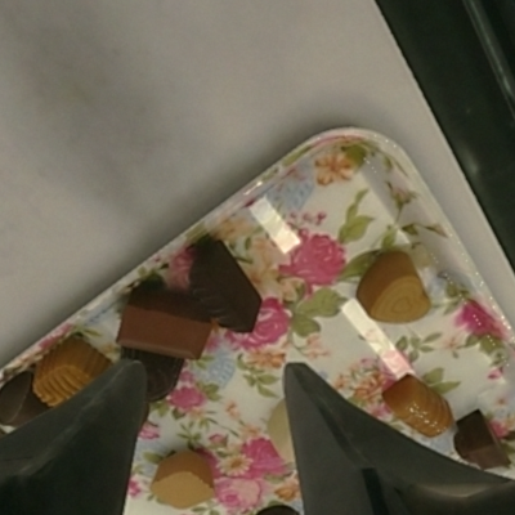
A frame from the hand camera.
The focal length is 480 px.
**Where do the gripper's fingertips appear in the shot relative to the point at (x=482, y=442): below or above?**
above

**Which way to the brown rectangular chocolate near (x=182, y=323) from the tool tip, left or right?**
left

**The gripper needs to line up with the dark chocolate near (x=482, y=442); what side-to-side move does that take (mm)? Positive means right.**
+123

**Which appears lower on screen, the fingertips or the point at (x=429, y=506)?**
the point at (x=429, y=506)

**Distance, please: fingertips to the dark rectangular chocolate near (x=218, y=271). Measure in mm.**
45

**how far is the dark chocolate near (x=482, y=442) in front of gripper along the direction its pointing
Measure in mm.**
19

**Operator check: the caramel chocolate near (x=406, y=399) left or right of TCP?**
right

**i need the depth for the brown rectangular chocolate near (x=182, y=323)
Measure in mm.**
193

